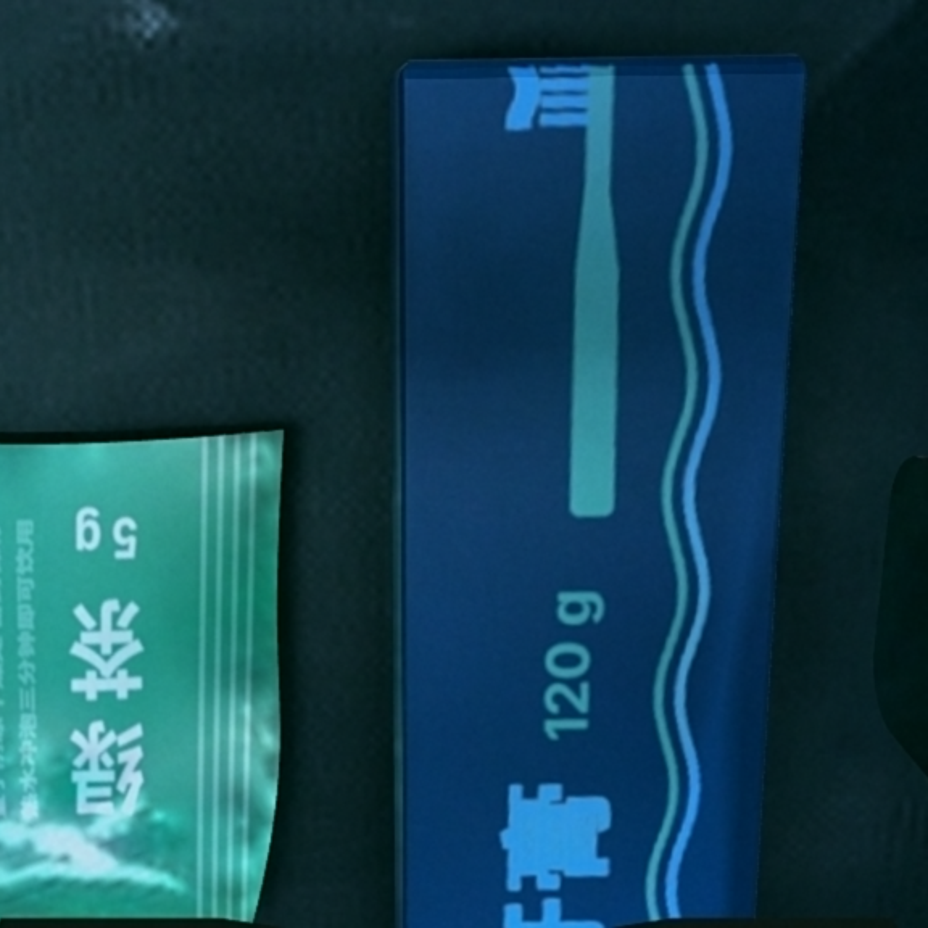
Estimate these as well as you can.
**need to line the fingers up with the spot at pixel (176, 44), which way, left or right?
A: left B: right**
A

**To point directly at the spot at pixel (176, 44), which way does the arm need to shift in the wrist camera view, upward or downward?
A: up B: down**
A

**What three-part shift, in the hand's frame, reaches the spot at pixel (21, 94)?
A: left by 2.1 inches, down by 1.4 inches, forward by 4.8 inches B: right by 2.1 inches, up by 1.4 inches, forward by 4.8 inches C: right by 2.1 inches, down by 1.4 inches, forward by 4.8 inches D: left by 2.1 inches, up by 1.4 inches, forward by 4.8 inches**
D

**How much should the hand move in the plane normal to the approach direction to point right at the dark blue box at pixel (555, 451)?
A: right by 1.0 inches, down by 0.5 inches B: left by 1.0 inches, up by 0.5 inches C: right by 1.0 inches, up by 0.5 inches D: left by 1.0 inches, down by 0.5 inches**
A

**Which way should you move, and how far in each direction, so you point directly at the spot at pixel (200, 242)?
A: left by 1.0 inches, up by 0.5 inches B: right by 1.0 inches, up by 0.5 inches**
A

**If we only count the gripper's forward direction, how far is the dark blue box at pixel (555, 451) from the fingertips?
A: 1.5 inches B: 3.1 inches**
B

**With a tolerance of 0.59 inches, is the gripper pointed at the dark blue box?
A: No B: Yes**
A

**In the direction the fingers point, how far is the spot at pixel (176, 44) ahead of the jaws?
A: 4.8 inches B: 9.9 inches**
A

